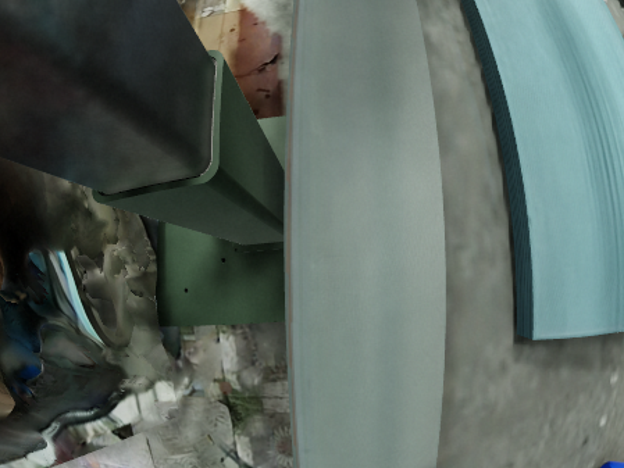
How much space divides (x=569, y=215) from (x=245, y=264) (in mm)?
759

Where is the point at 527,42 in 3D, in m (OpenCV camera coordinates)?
(0.105, -0.102, 0.121)

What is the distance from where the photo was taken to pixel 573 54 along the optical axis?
113 millimetres

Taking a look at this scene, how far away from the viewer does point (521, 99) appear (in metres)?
0.122

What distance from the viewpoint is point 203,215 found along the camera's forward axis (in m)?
0.406

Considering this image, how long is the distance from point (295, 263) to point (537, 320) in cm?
10.6

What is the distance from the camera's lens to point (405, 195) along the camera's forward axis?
0.127 m

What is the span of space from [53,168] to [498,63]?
29.6 cm

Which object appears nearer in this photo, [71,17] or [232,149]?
[71,17]

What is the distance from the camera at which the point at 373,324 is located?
0.401 ft

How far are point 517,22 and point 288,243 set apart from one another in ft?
0.539

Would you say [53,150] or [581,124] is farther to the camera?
[53,150]

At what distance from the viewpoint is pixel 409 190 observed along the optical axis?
127mm

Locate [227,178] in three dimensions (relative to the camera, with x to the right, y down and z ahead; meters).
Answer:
(-0.080, -0.053, 0.298)

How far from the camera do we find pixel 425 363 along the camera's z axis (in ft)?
0.389

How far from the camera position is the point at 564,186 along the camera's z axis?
112mm

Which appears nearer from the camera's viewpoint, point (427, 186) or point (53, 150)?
point (427, 186)
